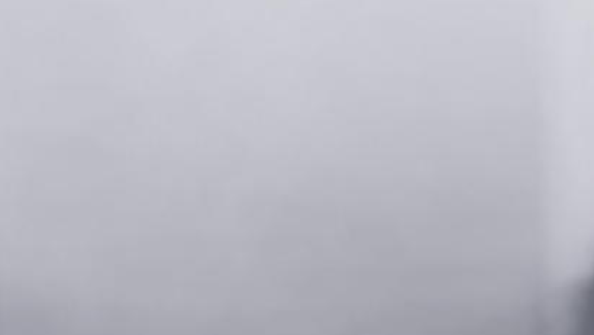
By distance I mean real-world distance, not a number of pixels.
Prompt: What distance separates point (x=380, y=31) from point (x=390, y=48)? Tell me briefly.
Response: About 0.1 cm.

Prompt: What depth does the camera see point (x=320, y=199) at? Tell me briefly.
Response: It's roughly 6.9 cm from the lens.

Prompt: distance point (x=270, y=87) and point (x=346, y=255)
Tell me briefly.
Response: Close to 0.9 cm.

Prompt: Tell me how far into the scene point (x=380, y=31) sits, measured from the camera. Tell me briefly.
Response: The camera is 6.9 cm from point (x=380, y=31).

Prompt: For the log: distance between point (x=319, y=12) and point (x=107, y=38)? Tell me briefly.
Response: It comes to 1.0 cm.

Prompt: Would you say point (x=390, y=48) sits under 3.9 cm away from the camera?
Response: Nope

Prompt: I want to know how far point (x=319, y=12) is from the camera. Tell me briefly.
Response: 6.9 cm or so.

